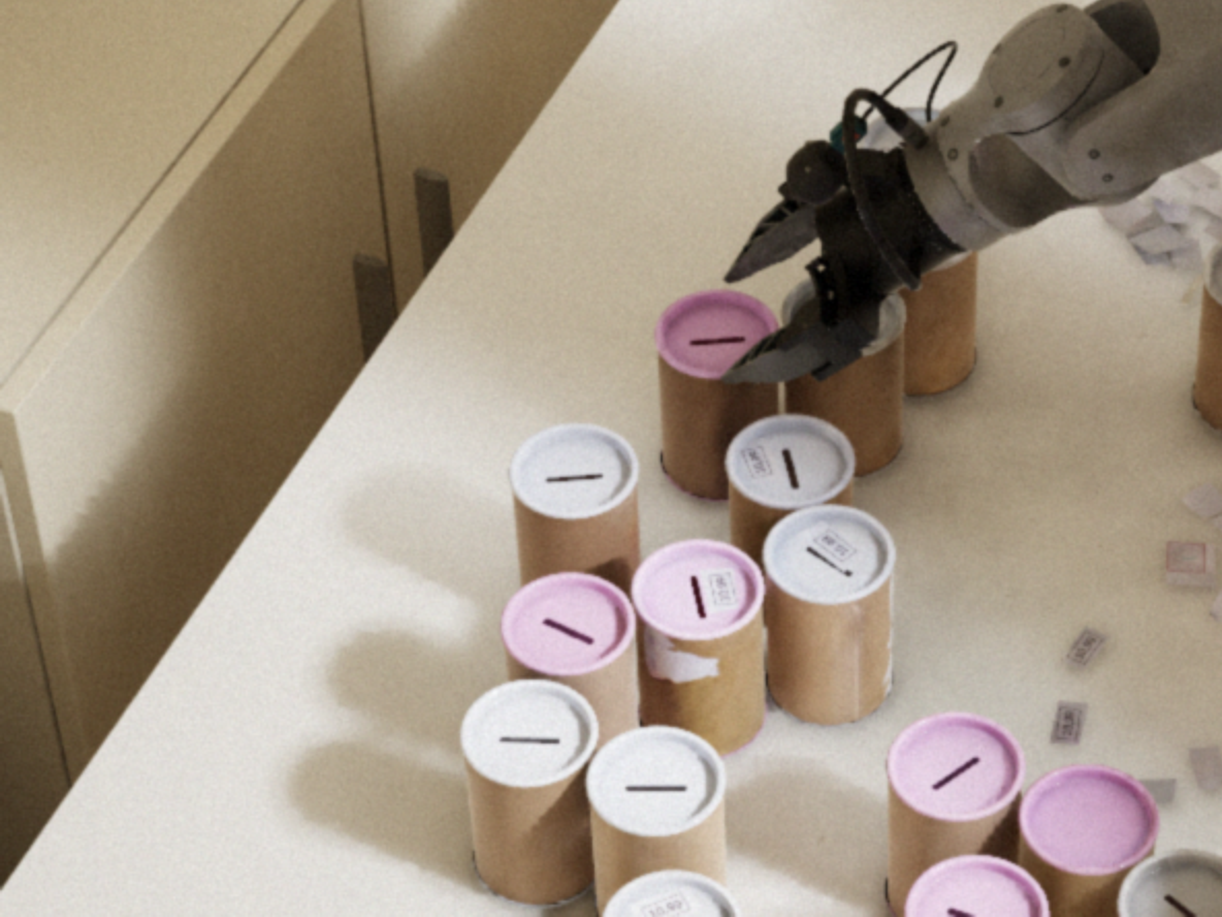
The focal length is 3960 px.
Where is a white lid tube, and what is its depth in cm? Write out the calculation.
Location: (804, 639)
Endpoints: (767, 650), (891, 650)
Size in the image = 891 - 767 = 124 px
Physical size ≈ 6.8 cm
Depth = focal length · physical size / size in the image = 3960 · 6.8 / 124 = 217.2 cm
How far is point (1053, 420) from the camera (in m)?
2.383
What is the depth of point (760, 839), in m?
2.160
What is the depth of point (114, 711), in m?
2.685
